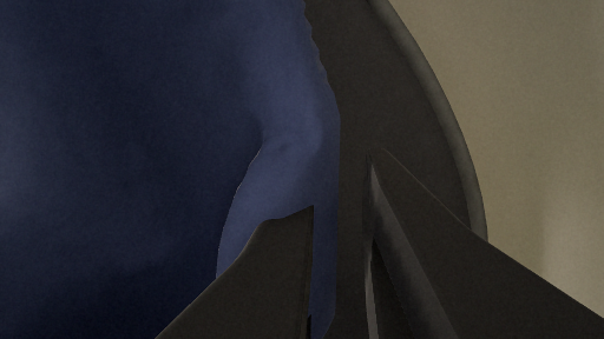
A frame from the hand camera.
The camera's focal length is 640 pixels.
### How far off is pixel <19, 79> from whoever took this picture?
approximately 6.2 cm

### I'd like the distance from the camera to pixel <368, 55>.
approximately 15.9 cm

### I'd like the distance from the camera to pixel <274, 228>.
approximately 7.6 cm

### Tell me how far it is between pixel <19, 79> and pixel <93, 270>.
approximately 2.5 cm

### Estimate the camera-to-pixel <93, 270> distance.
approximately 7.6 cm

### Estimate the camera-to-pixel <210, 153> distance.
approximately 8.1 cm

